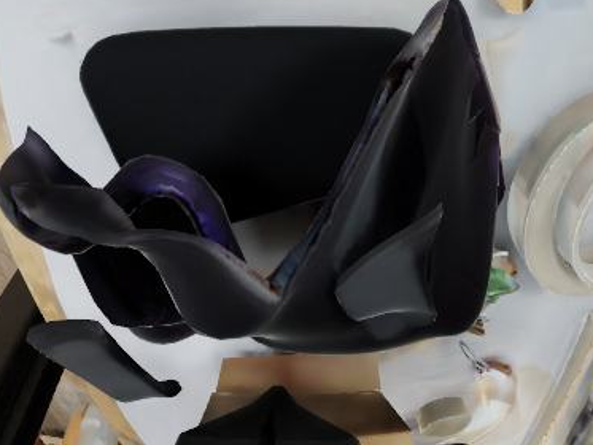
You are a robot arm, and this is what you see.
**The wide masking tape roll at <533, 240> or the surface at <366, 29>, farther from camera?**
The wide masking tape roll at <533, 240>

**From where this photo was taken, how far away is the black curved shell at <355, 290> in centimeters? Spell it out.**
Twelve centimetres

**How far off is the black curved shell at <355, 290> from the wide masking tape roll at <533, 240> in centimeters? Spell it out.**
Thirteen centimetres

**Depth order question: does the surface at <304, 356> come after the surface at <437, 13> going away from the camera? Write 1 for yes and 0 for no.**
1

**Out of the surface at <236, 193> and the surface at <445, 274>, which one is the farther away?**
The surface at <236, 193>

**How far away does the surface at <347, 280> sit from the point where this was shot in centimeters? Spell it out.**
Eleven centimetres

**Find the real distance, not the image one, between the surface at <364, 310> and the surface at <437, 13>. In centimeters, please. Spell it out.**
Eight centimetres

